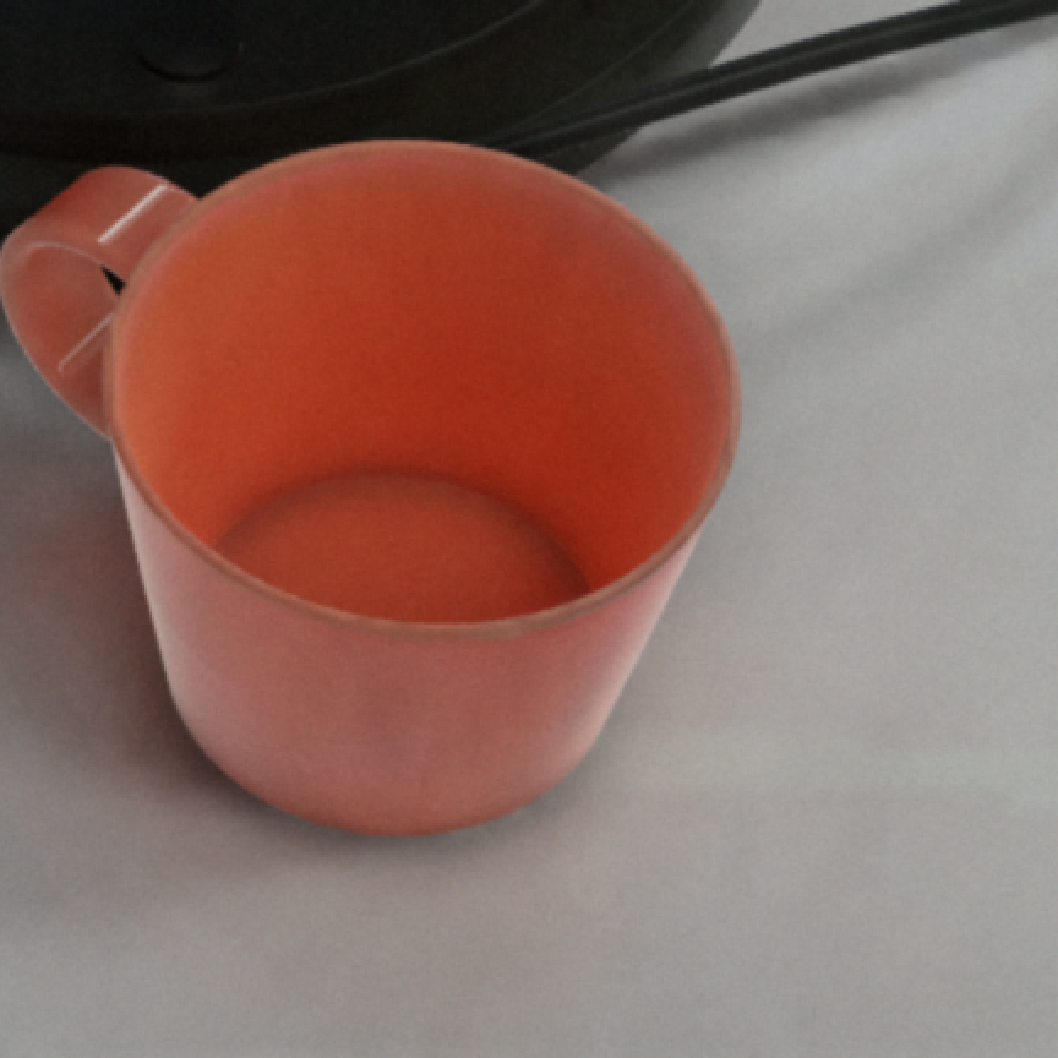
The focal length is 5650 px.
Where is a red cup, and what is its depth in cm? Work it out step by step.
Location: (336, 481)
Edge pixels: (293, 154), (563, 776)
Apparent span = sqrt((563 - 293)^2 + (776 - 154)^2) = 678 px
Physical span: about 6.4 cm
Distance from the camera = focal length * physical span / apparent span = 5650 * 6.4 / 678 = 53.3 cm
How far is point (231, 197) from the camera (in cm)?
52.7
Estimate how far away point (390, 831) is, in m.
0.53
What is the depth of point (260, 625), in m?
0.50
